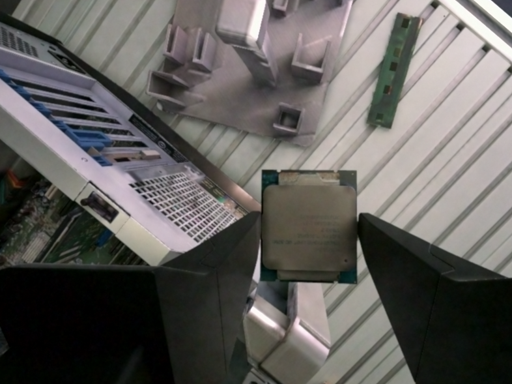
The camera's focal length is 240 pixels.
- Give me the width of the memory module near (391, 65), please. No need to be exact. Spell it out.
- three centimetres
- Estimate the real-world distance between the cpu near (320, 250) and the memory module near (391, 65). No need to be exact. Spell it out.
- twenty-seven centimetres
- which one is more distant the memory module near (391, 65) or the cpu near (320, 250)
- the memory module
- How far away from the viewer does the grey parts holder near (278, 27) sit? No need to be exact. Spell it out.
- twenty-nine centimetres
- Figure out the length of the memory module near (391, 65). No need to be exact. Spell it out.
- fourteen centimetres
